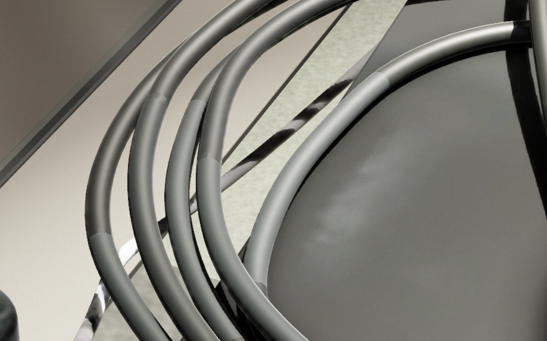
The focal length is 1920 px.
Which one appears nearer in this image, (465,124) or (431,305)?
(431,305)

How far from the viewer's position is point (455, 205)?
465 millimetres

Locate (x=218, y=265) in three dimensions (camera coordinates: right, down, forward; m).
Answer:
(-0.012, 0.021, 0.429)

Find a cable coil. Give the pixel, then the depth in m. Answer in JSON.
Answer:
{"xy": [247, 286], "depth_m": 0.420}

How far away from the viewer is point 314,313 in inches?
17.08

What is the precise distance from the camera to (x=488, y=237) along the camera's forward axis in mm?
455

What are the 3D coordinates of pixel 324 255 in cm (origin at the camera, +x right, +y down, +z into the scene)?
(1.2, 2.0, 45.0)

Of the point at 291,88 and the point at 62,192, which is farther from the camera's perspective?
the point at 291,88

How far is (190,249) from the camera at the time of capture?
44.2cm

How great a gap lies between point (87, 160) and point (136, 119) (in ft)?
4.88

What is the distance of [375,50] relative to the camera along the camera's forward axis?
516 millimetres

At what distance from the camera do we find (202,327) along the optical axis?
1.351ft

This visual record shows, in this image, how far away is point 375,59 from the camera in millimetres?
513

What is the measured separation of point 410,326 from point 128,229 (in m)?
1.45

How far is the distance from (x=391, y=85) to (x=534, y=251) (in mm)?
70

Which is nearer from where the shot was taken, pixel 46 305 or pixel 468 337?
pixel 468 337

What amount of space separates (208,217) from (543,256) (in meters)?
0.08

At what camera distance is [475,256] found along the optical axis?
17.71 inches
